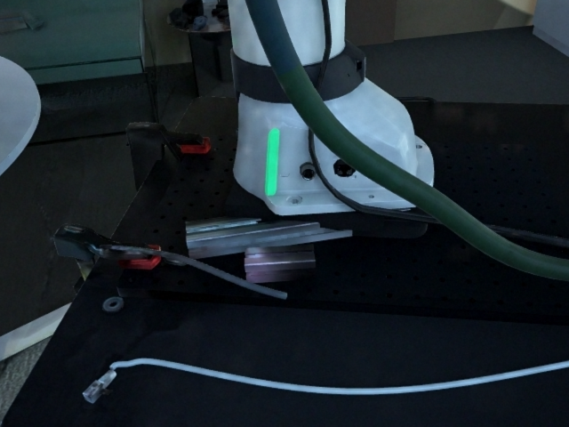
What's the distance between the spot at pixel [245, 189] and the spot at pixel [447, 423] in inches? Return JSON. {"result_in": 12.0}
What's the distance between the spot at pixel [218, 382] and the spot at pixel [162, 371] in inches? Return JSON. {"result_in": 2.0}
What's the distance between the spot at pixel [181, 412] and the spot at pixel [215, 221] in inches? Return JSON. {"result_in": 8.0}
